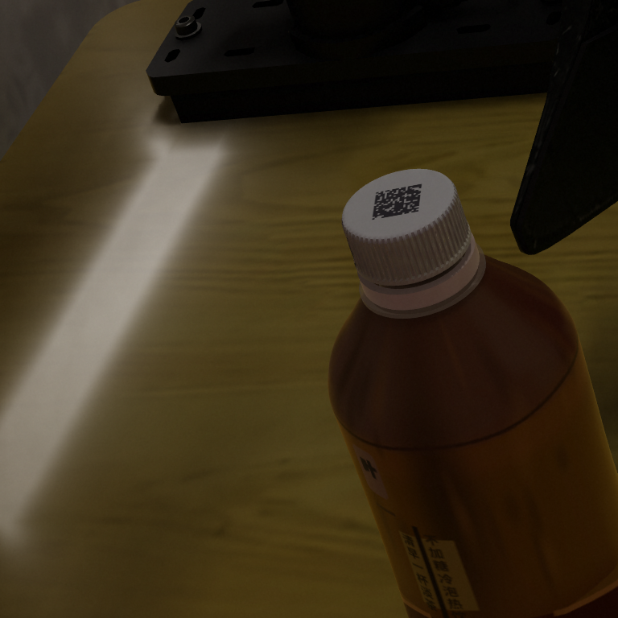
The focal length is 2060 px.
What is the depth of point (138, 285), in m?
0.844
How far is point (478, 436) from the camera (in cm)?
49.6
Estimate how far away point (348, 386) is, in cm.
51.0
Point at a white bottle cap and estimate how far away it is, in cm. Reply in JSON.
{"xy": [389, 224], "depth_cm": 48.7}
